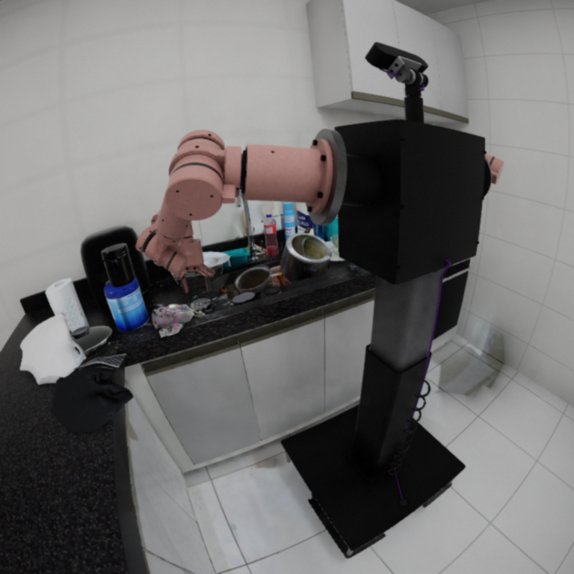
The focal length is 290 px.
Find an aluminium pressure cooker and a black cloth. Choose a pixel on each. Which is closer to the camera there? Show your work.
Aluminium pressure cooker: pixel (312, 248), depth ≈ 131.3 cm
Black cloth: pixel (78, 397), depth ≈ 54.3 cm
Depths: 54.3 < 131.3
Closer: black cloth
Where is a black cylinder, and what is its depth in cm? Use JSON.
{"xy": [122, 270], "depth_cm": 83.6}
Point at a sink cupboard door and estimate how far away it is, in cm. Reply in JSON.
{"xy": [193, 384], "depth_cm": 99.3}
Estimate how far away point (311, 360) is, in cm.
122.0
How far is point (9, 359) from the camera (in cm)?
68.9
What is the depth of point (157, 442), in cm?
94.6
